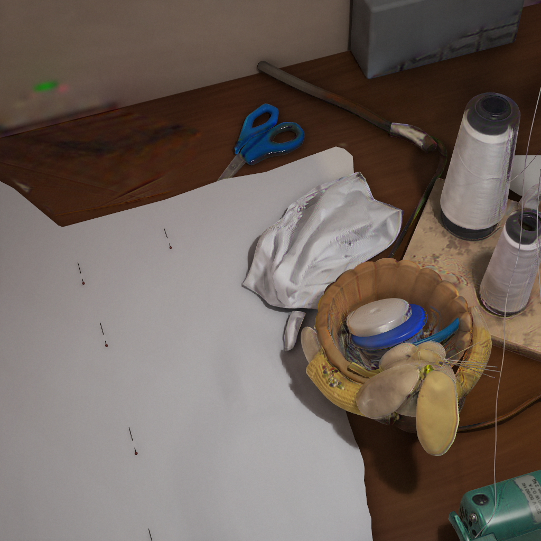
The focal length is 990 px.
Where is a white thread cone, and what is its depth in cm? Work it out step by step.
Location: (465, 215)
Edge pixels: (450, 159), (511, 171)
Apparent size = √((511 - 450)² + (171 - 159)²) = 62 px
Actual size ≈ 6.2 cm
Distance from the camera = focal length × actual size / apparent size = 990 × 6.2 / 62 = 99.0 cm
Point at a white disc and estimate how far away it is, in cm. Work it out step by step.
Location: (384, 320)
Edge pixels: (347, 327), (410, 306)
Apparent size = √((410 - 347)² + (327 - 306)²) = 66 px
Actual size ≈ 6.3 cm
Distance from the camera = focal length × actual size / apparent size = 990 × 6.3 / 66 = 94.5 cm
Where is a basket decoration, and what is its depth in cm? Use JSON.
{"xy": [416, 381], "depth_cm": 82.9}
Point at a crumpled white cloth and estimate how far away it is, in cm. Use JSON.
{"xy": [317, 232], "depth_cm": 103.3}
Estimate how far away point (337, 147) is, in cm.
115.4
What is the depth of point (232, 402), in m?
0.953
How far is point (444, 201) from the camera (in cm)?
103.4
